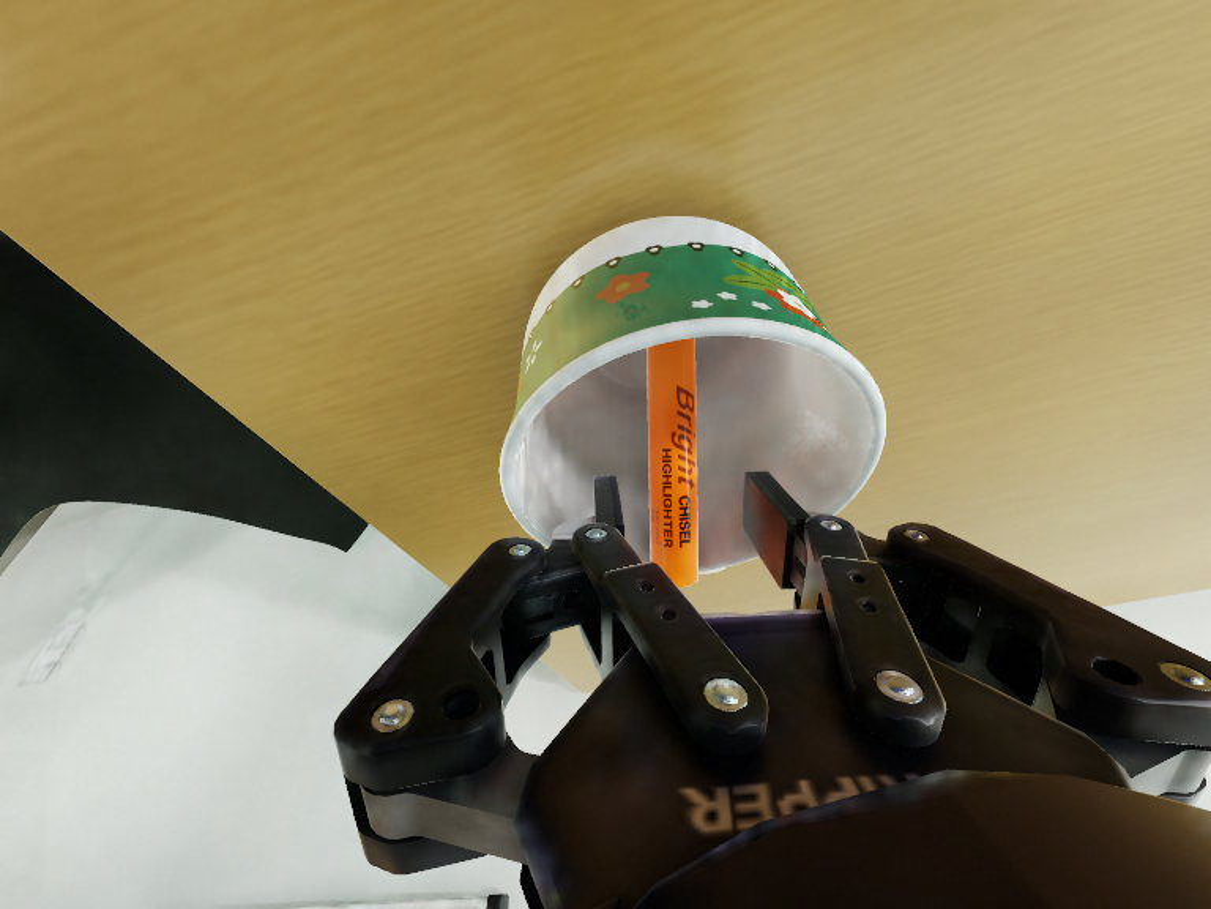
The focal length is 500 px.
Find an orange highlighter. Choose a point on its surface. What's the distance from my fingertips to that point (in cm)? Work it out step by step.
Where the fingertips would meet: pixel (678, 498), depth ≈ 17.3 cm
Orange highlighter: pixel (669, 513), depth ≈ 18.1 cm
Forward = object depth - fingertip depth = 18.1 - 17.3 = 0.8 cm
Right of the fingertips ≈ -0.2 cm
Down from the fingertips ≈ 0.6 cm
Distance = √(forward² + right² + down²) = √(0.8² + (-0.2)² + 0.6²) = 1.0 cm
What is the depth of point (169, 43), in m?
0.14
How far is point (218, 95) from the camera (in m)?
0.15
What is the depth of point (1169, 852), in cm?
3.4
